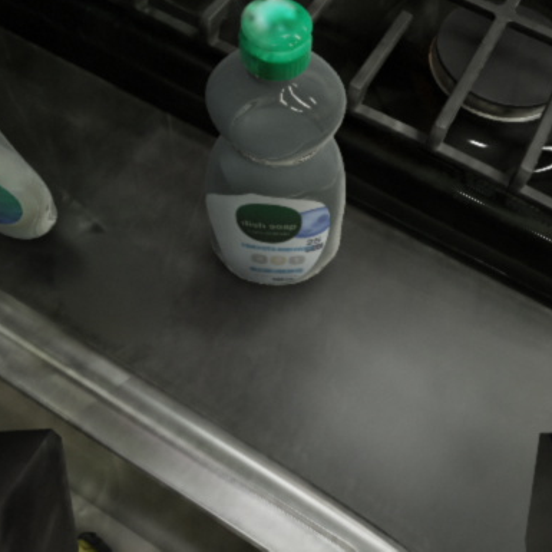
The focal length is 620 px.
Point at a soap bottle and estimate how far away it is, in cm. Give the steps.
Pixel: (261, 232)
Edges: (206, 166), (343, 168)
Apparent size = sqrt((343 - 206)^2 + (168 - 166)^2) = 137 px
Actual size: about 7.4 cm
Depth = focal length * actual size / apparent size = 620 * 7.4 / 137 = 33.5 cm
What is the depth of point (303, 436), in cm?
39.0
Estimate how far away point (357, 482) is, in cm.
38.0
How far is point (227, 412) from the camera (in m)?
0.39
